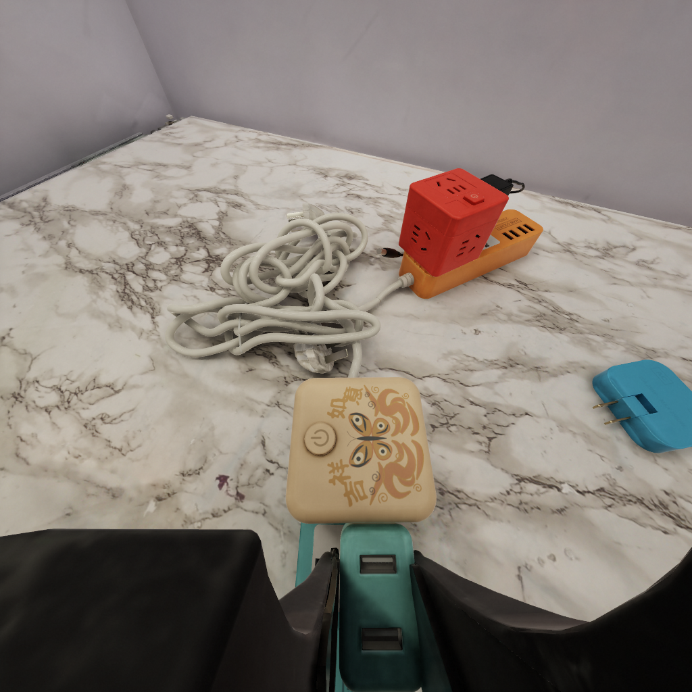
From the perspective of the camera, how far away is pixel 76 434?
20.0 cm

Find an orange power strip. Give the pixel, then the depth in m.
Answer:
[509,226], 0.289 m

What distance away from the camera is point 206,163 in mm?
434

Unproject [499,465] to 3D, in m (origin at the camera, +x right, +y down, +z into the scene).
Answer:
(0.110, 0.085, 0.189)

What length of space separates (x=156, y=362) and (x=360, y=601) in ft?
0.775

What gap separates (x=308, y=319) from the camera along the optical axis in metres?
0.195

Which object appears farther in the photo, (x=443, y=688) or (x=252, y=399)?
(x=252, y=399)

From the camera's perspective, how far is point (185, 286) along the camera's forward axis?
0.283 meters

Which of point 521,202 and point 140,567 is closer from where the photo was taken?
point 140,567

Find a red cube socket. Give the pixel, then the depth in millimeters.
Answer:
[441,235], 215 millimeters

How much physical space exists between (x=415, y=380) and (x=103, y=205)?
1.563ft

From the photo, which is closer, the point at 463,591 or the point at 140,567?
the point at 140,567

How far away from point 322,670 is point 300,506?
0.176ft

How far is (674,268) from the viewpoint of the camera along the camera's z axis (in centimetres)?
30.0

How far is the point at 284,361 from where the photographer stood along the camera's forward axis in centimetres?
23.4

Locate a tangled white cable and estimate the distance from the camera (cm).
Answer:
[309, 351], 20.7 cm

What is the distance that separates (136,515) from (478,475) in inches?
9.03

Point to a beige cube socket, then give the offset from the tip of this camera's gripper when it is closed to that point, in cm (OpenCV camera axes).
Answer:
[367,422], offset (-0.2, -4.7, 0.4)

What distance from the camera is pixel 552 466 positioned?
18.8 centimetres

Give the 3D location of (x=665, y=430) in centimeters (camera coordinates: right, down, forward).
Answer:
(22.5, 5.9, 18.6)

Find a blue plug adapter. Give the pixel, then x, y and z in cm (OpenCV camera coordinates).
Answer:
(674,406), at (24.2, 4.5, 19.5)

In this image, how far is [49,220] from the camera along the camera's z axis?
0.347 m
